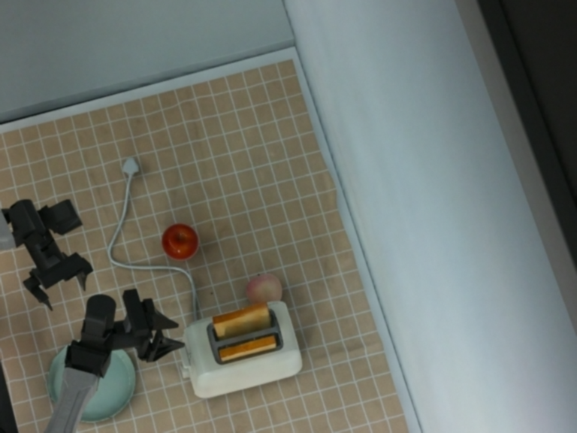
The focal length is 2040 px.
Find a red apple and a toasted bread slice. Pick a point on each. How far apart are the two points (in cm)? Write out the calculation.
Red apple: pixel (174, 236), depth ≈ 430.1 cm
Toasted bread slice: pixel (265, 343), depth ≈ 406.7 cm
Offset across the image ≈ 28.7 cm
Depth offset = 430.1 − 406.7 = 23.4 cm
Total distance = √(offset across the image² + depth offset²) = √(28.7² + 23.4²) = 37.0 cm
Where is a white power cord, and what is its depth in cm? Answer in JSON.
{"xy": [130, 165], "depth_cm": 439.5}
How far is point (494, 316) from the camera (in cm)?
324.8
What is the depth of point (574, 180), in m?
2.575
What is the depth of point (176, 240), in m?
4.300
